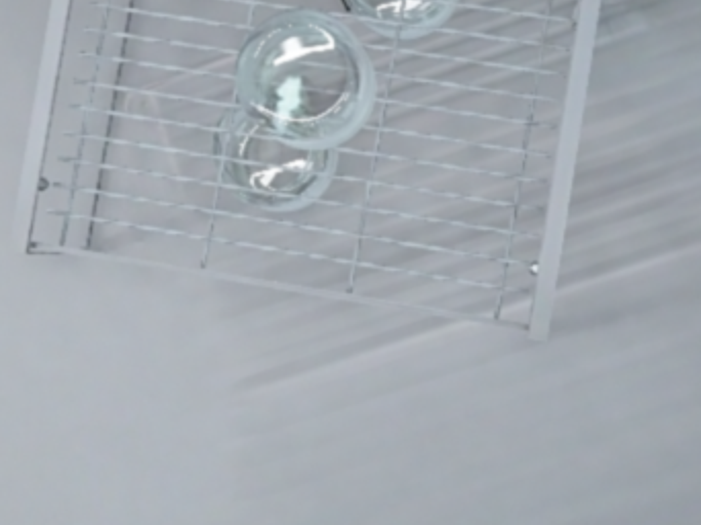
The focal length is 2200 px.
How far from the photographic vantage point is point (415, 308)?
1.368 metres

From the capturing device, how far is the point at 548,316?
1346 mm

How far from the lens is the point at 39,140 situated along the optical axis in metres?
1.373

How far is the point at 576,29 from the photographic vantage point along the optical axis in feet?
4.424

